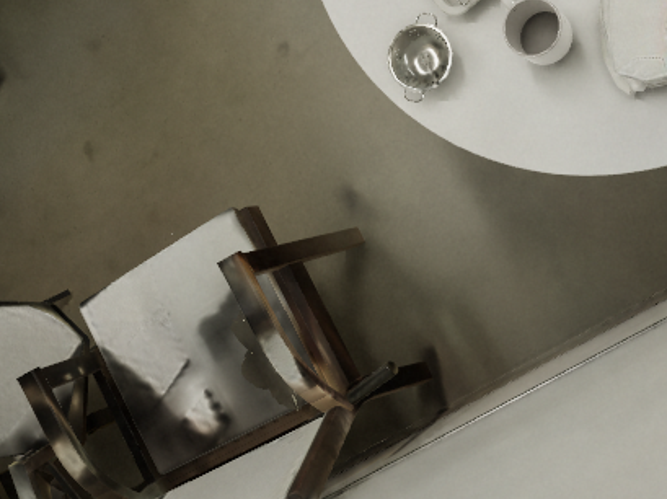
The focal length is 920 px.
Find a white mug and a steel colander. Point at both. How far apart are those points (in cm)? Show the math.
White mug: at (537, 38), depth ~ 134.5 cm
Steel colander: at (410, 44), depth ~ 138.8 cm
Difference in the image plane ~ 18.9 cm
Depth difference = 138.8 - 134.5 = 4.3 cm
Total distance = sqrt(difference in the image plane**2 + depth difference**2) = sqrt(18.9**2 + 4.3**2) = 19.4 cm
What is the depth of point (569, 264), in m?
2.10
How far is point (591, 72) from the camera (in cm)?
133.3
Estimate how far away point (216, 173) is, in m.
2.32
